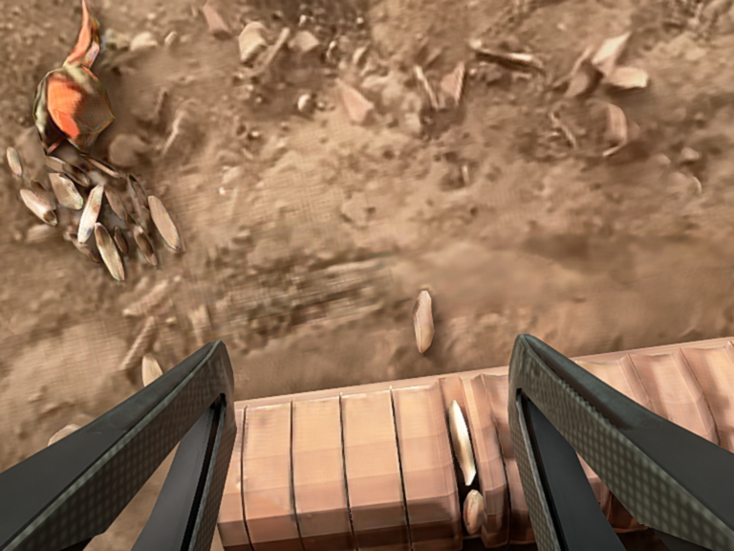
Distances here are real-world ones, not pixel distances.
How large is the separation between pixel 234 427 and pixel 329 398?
0.083 metres

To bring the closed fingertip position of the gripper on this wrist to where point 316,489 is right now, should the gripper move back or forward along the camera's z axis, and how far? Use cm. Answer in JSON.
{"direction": "forward", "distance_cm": 6.3}

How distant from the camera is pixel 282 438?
6.68 inches

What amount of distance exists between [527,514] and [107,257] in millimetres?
203

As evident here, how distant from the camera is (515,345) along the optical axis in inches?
3.82

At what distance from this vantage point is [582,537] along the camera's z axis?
0.250 ft

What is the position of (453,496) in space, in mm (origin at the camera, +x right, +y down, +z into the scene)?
(33, 85, 160)

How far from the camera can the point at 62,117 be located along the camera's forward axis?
0.565 feet

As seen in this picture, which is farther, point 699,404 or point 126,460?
point 699,404

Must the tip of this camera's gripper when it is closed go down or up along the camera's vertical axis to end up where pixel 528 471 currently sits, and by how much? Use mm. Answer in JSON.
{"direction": "down", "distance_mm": 20}

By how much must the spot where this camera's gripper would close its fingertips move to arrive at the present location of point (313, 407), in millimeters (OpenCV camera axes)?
(-23, 35, 77)

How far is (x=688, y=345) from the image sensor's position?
0.178m

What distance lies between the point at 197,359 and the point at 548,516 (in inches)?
2.97

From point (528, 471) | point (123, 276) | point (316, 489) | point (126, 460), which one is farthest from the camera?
point (123, 276)

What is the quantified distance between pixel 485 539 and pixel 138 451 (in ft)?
0.531

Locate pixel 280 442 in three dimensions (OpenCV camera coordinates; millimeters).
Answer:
(-35, 68, 169)

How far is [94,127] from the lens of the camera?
17.9cm

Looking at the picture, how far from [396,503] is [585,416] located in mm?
118

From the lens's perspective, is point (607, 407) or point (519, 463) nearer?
point (607, 407)

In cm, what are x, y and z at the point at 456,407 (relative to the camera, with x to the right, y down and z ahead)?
(3.6, 5.4, 17.0)

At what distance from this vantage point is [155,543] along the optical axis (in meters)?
0.077

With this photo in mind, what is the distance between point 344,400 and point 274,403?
3.1 cm

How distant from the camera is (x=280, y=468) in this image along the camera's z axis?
16.5 centimetres

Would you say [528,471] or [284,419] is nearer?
[528,471]

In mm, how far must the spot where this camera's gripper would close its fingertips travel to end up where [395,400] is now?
82

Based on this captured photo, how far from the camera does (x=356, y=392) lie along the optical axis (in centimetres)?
17.9

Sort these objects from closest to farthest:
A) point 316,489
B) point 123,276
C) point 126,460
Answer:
1. point 126,460
2. point 316,489
3. point 123,276
